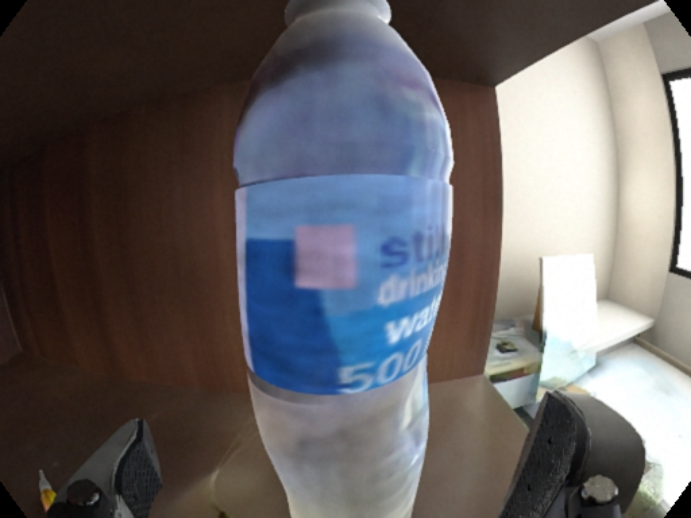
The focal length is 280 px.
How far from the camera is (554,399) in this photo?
0.050 m

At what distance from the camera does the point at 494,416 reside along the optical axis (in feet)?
0.572

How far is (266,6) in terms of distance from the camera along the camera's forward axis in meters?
0.088

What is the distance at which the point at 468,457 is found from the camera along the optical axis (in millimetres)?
141

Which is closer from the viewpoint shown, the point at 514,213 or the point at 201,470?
the point at 201,470

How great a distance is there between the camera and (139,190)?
0.589 ft

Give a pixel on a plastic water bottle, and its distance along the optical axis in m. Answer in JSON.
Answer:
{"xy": [323, 95], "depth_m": 0.044}

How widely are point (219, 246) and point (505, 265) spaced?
5.008 feet

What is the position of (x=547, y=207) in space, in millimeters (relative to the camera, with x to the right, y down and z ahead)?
(1160, -299, 1321)

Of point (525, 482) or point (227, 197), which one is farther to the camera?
point (227, 197)

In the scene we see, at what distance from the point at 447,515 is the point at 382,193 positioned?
168 mm

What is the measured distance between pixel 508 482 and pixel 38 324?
1.622 ft

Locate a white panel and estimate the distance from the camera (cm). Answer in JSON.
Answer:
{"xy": [567, 309], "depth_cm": 100.1}

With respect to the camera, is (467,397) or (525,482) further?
(467,397)

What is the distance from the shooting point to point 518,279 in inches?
55.09

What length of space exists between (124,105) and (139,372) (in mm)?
245

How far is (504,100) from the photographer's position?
1.187m

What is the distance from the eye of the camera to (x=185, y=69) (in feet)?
0.432

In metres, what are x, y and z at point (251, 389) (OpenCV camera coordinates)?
(-0.024, 0.033, 0.065)
